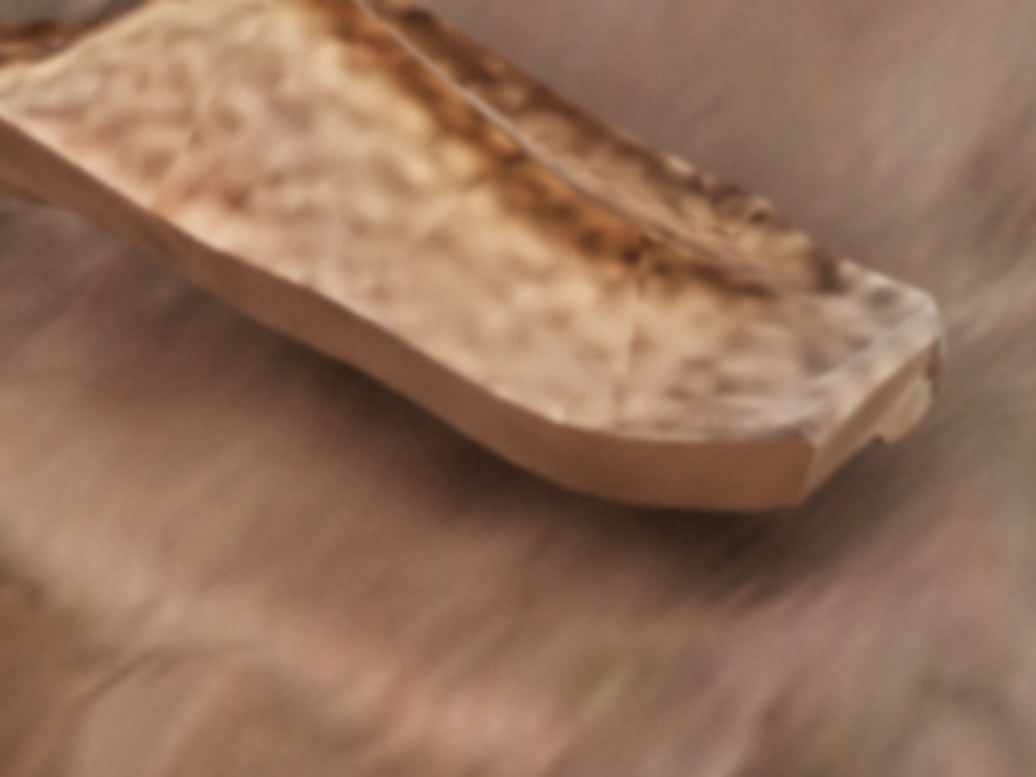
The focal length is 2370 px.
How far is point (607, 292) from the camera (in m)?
0.148
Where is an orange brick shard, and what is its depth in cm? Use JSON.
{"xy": [533, 246], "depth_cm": 14.9}
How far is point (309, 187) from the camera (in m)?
0.149
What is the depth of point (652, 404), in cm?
14.3
